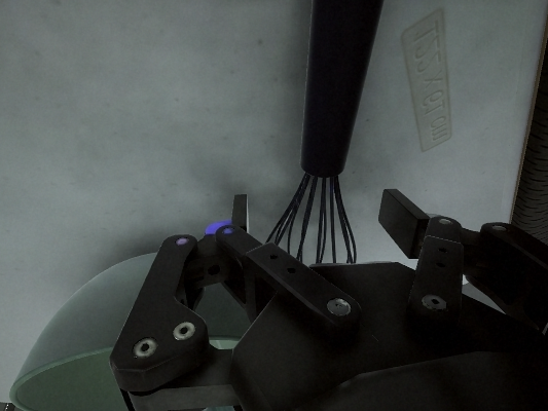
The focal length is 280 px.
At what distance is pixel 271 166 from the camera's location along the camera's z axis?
157mm

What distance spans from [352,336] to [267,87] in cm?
10.2

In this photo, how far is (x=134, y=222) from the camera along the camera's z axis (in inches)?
6.49

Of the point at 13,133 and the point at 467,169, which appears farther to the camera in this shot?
the point at 467,169

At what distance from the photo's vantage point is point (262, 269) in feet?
0.295

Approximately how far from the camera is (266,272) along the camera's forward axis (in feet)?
0.290

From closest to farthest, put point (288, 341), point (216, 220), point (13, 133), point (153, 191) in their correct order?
point (288, 341) < point (13, 133) < point (153, 191) < point (216, 220)

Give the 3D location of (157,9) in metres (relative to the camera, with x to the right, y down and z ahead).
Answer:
(-0.041, -0.068, 0.096)

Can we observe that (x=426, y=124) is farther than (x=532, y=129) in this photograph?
No

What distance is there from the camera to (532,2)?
124mm

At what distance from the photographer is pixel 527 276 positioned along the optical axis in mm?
103

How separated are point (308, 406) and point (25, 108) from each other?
14.2 cm

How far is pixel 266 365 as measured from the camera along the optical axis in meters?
0.067

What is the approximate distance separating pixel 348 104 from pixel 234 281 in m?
0.085

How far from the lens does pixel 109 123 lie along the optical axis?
0.393 feet

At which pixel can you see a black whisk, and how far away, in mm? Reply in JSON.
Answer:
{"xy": [344, 25], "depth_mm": 89}

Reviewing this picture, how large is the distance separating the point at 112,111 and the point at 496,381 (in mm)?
140

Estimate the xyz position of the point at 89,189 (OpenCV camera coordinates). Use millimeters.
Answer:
(-96, -8, 142)
